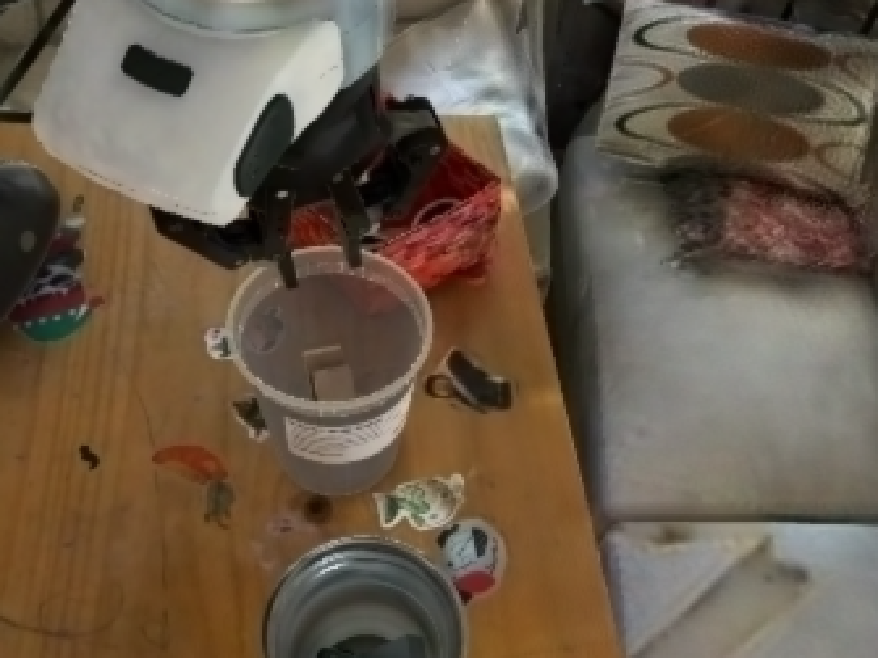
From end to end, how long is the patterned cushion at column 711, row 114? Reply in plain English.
46 cm or so.

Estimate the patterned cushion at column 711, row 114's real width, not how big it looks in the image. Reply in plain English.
That'd be about 28 cm.

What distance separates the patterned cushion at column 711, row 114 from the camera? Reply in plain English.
The camera is 143 cm from the patterned cushion at column 711, row 114.

